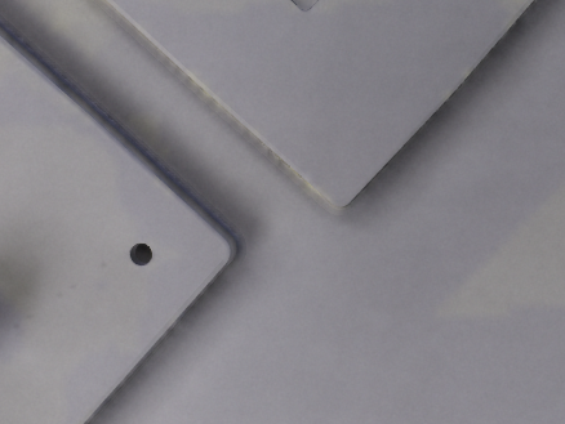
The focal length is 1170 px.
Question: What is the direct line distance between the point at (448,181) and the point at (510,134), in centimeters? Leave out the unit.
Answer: 1.2

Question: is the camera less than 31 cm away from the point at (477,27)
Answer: yep

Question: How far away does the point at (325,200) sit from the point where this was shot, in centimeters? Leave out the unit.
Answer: 18.3

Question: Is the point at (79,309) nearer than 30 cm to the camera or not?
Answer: yep

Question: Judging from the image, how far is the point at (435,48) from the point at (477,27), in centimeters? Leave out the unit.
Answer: 0.7

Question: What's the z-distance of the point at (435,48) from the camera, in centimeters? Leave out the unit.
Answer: 17.3

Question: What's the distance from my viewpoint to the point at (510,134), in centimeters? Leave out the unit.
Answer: 18.1

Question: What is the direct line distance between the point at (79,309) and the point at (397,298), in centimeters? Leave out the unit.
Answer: 4.9

